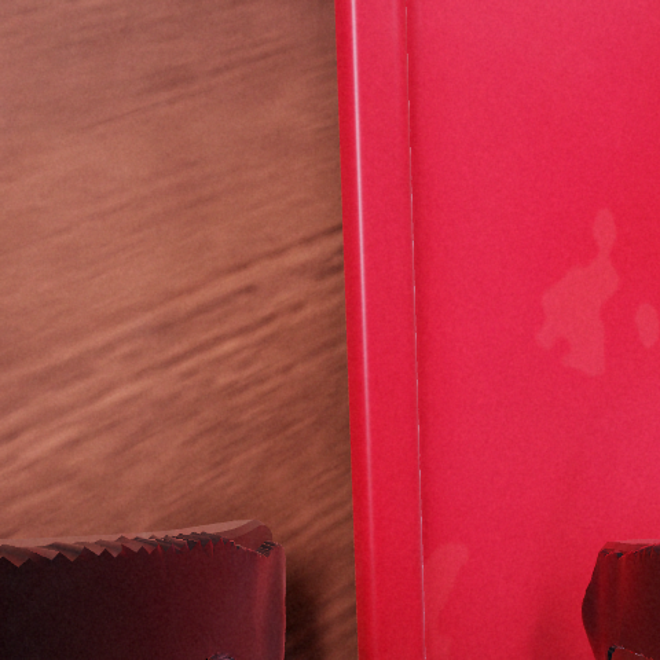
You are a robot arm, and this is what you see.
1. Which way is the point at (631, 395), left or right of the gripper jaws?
Right.
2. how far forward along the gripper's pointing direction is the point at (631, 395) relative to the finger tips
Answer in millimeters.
60mm.
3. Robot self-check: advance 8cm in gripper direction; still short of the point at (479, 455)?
No.
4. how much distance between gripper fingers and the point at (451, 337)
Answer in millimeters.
45mm.
